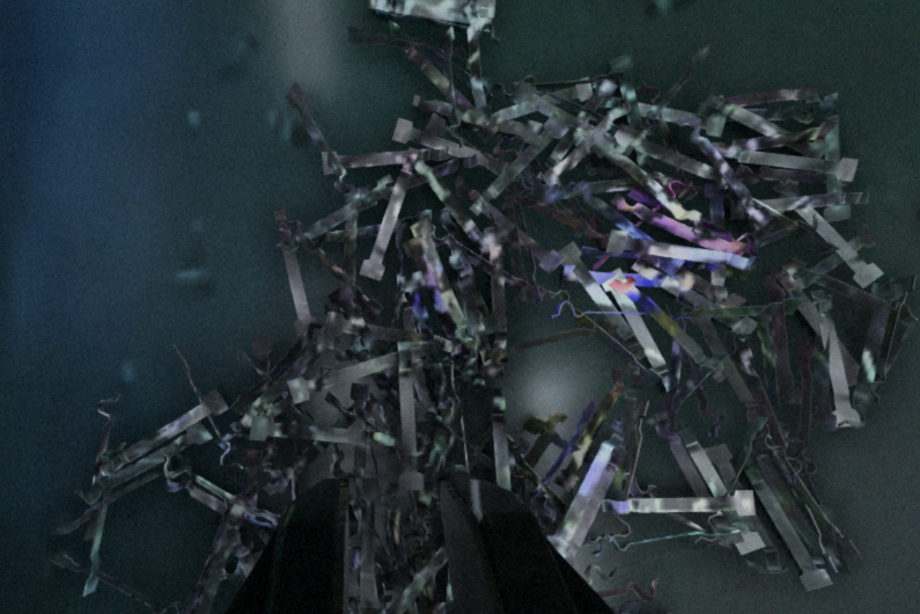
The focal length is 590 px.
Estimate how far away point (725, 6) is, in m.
0.159
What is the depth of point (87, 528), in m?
0.129
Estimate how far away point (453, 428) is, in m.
0.136
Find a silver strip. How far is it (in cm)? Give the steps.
Position in the image: (738, 502)
Endpoints: (601, 502), (754, 502)
Size in the image = 754 - 601 = 153 px
Actual size ≈ 3.3 cm
Depth = focal length · actual size / size in the image = 590 · 3.3 / 153 = 12.7 cm
